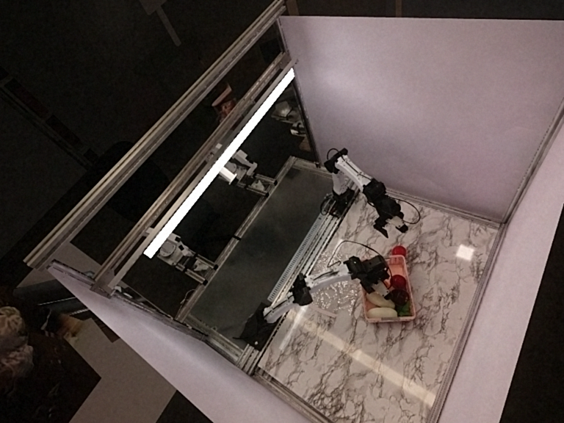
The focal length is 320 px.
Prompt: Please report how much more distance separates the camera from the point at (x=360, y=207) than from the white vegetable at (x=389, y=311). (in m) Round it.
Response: 0.4

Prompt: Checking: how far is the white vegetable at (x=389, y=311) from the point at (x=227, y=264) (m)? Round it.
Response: 0.9

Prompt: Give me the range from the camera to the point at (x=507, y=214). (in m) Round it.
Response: 1.5

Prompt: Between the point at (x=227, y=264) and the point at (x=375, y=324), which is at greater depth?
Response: point at (x=227, y=264)

